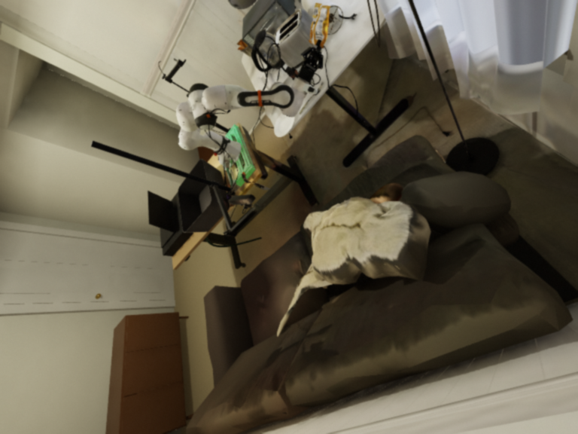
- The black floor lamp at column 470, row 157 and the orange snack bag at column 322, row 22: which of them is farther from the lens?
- the black floor lamp
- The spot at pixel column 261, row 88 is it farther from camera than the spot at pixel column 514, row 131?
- yes
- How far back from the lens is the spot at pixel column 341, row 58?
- 125cm
